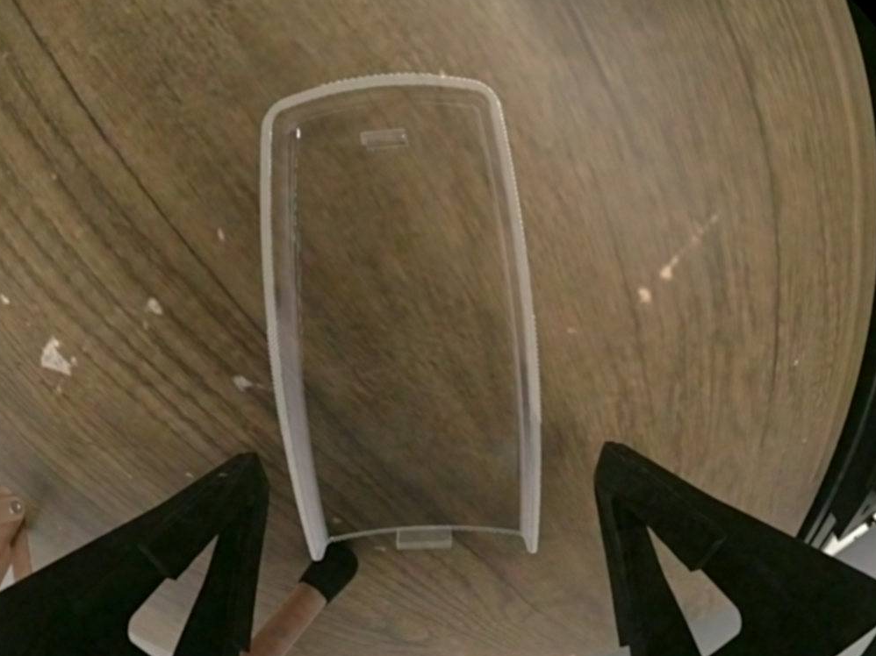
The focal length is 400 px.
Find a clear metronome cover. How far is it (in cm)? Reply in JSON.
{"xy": [404, 274], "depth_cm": 8.3}
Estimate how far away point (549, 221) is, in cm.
7.8
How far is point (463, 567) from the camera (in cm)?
17.0
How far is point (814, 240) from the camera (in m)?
0.072
